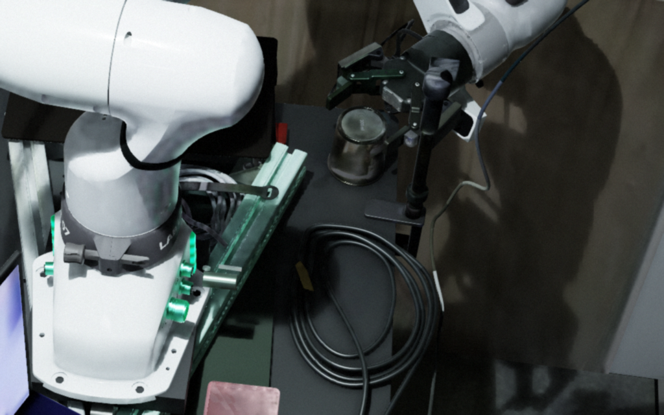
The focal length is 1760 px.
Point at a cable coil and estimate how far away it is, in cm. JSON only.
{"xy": [421, 315], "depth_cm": 192.4}
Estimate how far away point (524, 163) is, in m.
2.670
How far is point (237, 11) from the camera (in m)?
2.480
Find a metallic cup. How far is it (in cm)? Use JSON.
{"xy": [364, 162], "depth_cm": 201.5}
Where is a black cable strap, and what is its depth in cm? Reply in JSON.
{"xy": [233, 189], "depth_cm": 195.6}
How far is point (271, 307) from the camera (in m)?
1.907
